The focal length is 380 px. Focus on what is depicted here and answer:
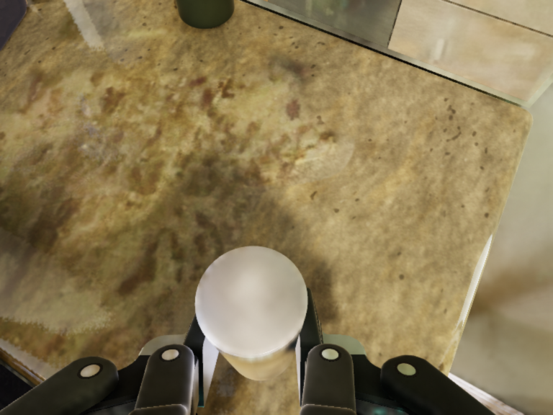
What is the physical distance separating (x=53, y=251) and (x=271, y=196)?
129 millimetres

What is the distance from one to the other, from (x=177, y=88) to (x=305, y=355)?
8.63 inches

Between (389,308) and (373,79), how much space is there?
162 mm

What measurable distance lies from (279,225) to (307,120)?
3.11 inches

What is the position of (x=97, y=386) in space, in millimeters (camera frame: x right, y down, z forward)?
(-42, 42, 90)

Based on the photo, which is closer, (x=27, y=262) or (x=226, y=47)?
(x=27, y=262)

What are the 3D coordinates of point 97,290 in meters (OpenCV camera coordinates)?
(-0.098, 0.045, 0.207)

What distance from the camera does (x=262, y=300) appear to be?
10.4 centimetres

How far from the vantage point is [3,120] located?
0.845 feet

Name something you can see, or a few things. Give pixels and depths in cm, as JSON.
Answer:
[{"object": "light tan cylinder", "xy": [246, 327], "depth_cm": 10.1}]

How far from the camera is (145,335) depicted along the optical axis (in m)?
0.197

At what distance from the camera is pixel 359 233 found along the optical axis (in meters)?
0.222

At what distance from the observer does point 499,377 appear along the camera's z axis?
80.1cm

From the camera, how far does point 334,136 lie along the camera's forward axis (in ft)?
0.825

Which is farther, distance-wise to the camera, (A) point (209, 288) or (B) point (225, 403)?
(B) point (225, 403)

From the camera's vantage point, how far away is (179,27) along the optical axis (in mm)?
297

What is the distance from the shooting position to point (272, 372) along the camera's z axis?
0.473 feet

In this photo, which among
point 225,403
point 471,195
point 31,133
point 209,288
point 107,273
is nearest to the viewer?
point 209,288
